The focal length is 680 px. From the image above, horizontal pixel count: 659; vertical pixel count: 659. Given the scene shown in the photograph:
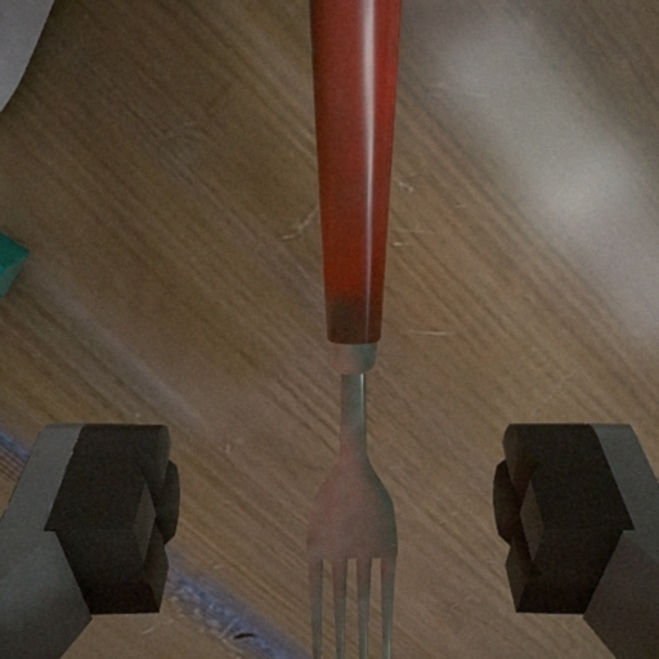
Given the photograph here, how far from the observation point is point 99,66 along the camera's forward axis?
25.6cm

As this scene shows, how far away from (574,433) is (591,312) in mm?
228

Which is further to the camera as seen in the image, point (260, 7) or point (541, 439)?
point (260, 7)

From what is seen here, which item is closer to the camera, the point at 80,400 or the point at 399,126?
the point at 399,126

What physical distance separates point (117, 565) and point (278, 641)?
31.6cm

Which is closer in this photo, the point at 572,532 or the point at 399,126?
the point at 572,532

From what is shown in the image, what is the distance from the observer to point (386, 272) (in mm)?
286

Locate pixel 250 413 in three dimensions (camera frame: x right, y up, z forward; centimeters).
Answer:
(-3.6, -3.8, 31.0)

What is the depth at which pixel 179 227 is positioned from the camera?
0.279 meters

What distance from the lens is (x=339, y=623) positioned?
0.569 ft

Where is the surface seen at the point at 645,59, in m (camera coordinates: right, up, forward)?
(0.119, 0.101, 0.256)

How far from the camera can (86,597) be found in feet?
0.265

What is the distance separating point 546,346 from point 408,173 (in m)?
0.099

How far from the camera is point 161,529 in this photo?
8.8 centimetres

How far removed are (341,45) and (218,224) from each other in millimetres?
170

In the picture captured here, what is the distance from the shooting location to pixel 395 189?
0.274 m

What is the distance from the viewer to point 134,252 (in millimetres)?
282
